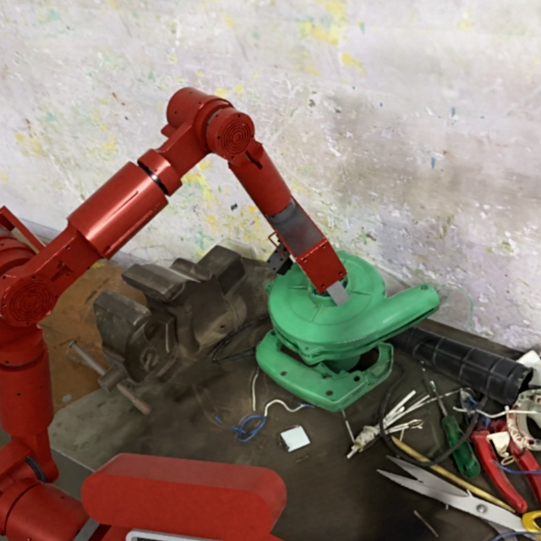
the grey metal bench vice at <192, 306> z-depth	40.9 in.
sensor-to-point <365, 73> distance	31.2 in.
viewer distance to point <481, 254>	34.7 in.
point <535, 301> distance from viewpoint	34.9 in.
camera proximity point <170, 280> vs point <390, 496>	Point <390, 496>.
